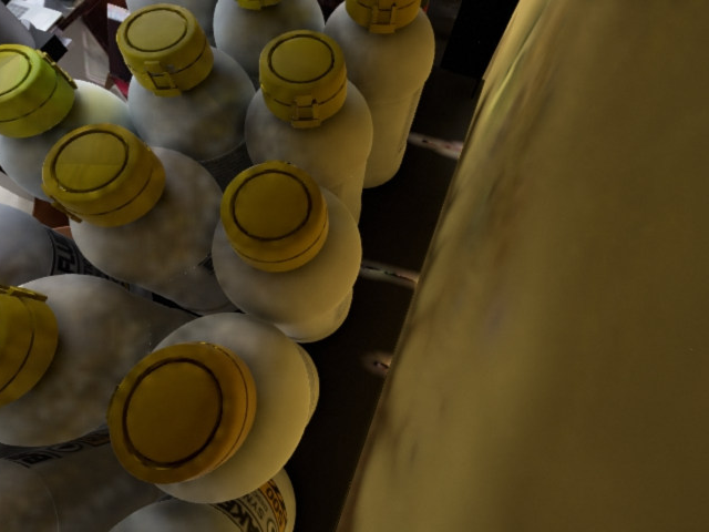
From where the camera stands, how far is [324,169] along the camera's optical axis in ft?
0.55

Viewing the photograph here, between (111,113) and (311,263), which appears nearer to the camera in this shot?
(311,263)

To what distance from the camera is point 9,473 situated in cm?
11.6

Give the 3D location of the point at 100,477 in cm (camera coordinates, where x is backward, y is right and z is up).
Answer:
(-15.0, -13.5, -11.1)

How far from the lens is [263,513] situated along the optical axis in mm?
151

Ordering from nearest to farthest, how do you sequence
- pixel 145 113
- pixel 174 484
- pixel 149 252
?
1. pixel 174 484
2. pixel 149 252
3. pixel 145 113

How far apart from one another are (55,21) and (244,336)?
1.47 meters

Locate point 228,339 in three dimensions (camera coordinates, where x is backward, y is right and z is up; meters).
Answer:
(-0.122, -0.053, -0.030)

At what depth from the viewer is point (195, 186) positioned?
149 mm

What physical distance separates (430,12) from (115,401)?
838mm

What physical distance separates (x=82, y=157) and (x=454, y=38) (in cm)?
37.4

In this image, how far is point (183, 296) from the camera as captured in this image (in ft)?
0.61

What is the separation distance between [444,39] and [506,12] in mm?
408

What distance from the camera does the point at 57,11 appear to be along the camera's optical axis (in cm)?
92.0

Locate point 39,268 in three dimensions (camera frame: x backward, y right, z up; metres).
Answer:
(-0.146, -0.166, -0.001)

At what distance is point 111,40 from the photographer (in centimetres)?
74.2

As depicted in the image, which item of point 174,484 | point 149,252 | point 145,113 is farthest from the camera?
point 145,113

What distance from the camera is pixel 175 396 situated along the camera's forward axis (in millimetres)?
92

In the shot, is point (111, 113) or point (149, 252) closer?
point (149, 252)

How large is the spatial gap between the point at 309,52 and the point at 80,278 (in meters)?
0.15

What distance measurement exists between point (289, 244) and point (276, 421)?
68 mm

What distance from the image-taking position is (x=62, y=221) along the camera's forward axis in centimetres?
120.3

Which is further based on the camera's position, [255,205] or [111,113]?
[111,113]
